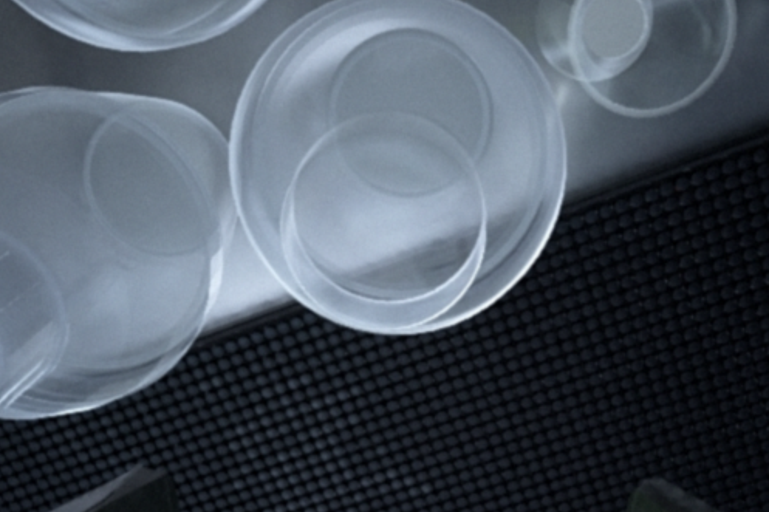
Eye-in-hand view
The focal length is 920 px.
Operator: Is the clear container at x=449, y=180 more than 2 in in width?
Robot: yes
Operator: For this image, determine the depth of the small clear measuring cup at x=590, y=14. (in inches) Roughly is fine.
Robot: The small clear measuring cup at x=590, y=14 sits about 12 in away.
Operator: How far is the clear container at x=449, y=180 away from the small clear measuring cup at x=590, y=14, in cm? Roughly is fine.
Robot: 16 cm
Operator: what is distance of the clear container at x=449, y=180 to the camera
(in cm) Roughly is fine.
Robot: 18 cm from the camera.
